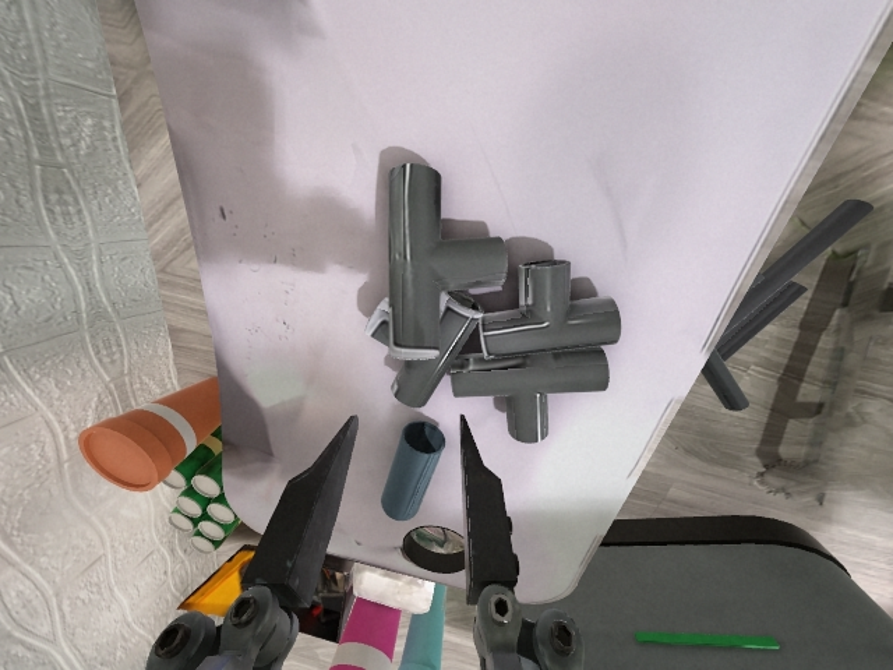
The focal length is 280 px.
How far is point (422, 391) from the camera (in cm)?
20.1
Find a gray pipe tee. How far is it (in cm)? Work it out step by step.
Location: (535, 316)
Edges: (542, 261), (553, 351)
Size in pixels = √((553 - 542)² + (351 - 261)²) = 91 px
Real size ≈ 5.9 cm
Distance from the camera = focal length · real size / size in pixels = 280 · 5.9 / 91 = 18.2 cm
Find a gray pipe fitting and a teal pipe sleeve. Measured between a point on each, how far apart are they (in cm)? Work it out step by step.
Gray pipe fitting: at (429, 268), depth ≈ 15.8 cm
Teal pipe sleeve: at (408, 493), depth ≈ 23.2 cm
Difference across the image ≈ 16.8 cm
Depth difference = 23.2 - 15.8 = 7.4 cm
Straight-line distance = √(difference across the image² + depth difference²) = √(16.8² + 7.4²) = 18.4 cm
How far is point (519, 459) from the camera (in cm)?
25.0
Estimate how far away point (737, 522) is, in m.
0.474
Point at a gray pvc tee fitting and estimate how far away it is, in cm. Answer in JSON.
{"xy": [528, 376], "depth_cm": 18.6}
